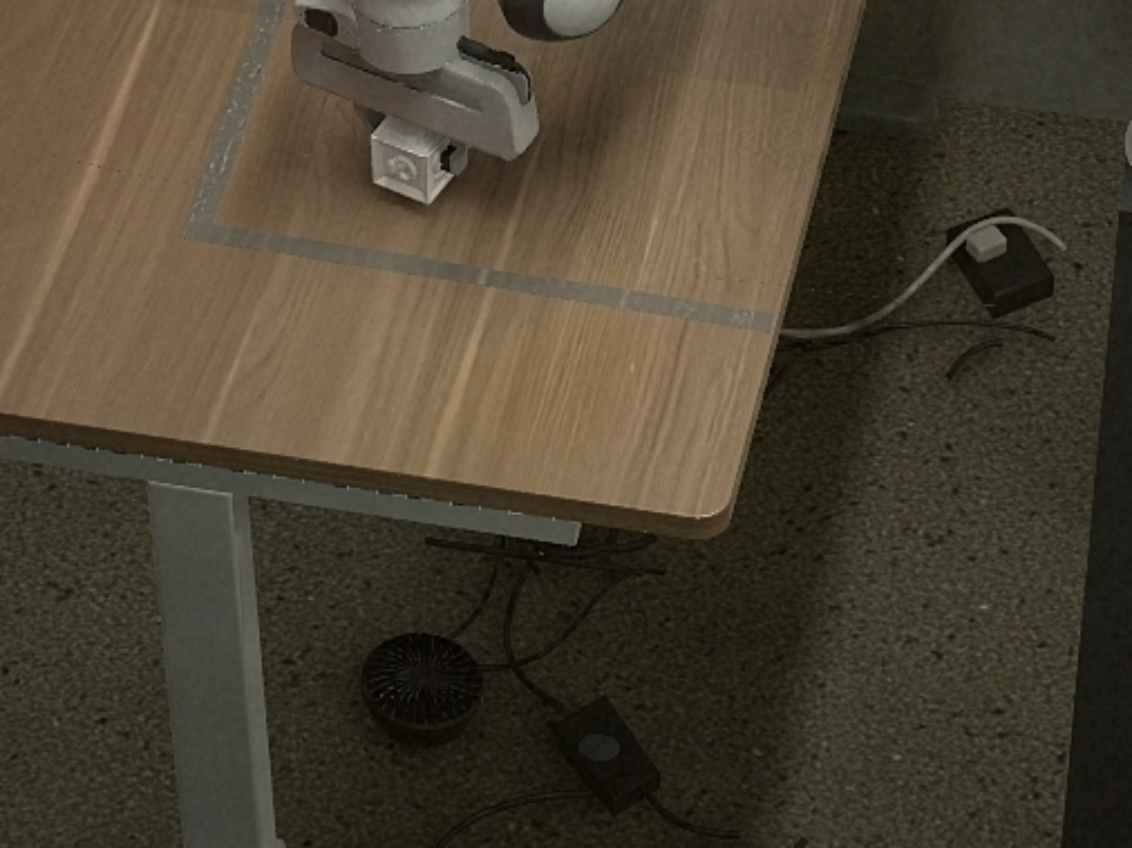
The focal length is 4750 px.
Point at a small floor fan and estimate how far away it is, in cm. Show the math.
Location: (441, 696)
Endpoints: (360, 690), (482, 690)
Span in pixels = 482 - 360 = 122 px
True span: about 11.7 cm
Distance from the camera = focal length * true span / span in pixels = 4750 * 11.7 / 122 = 455.5 cm
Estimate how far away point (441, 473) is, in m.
3.472
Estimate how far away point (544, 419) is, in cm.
350.6
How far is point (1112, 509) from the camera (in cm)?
387.6
